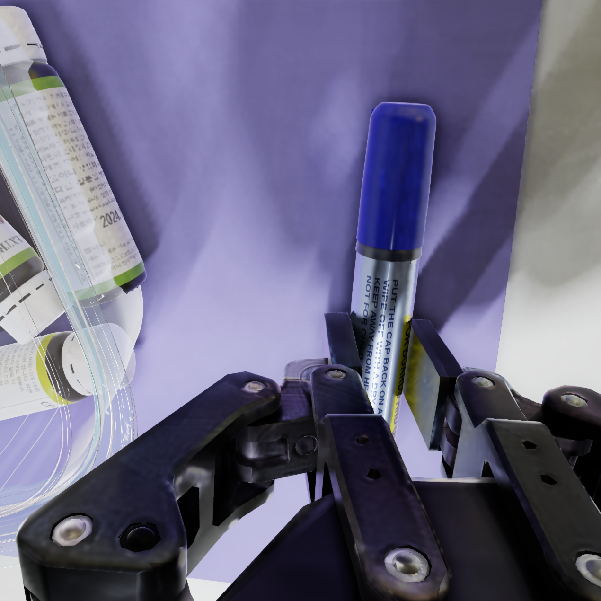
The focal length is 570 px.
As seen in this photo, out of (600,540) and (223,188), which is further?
(223,188)

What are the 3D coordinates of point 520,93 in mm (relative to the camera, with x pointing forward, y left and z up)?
(149, -58, 54)

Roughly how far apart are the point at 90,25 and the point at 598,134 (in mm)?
141

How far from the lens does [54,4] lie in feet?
0.509

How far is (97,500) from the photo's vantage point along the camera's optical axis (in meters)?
0.086

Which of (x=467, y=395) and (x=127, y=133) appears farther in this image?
(x=127, y=133)

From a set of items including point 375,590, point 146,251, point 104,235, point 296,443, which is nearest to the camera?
point 375,590

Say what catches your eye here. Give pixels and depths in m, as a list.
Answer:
- green banded bottle (79, 147): 0.151 m

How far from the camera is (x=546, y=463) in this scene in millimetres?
95

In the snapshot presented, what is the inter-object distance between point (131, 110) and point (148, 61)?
1.4 cm

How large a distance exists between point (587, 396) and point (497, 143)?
0.071 metres

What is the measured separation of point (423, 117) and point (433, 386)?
66 mm

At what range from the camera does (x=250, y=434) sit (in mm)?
117

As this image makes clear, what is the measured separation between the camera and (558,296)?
0.170 meters

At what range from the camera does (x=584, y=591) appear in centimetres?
7.0

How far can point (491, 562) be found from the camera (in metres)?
0.082

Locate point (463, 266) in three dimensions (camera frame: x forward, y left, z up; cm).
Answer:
(16.8, -4.8, 1.0)

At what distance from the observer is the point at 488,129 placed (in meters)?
0.153
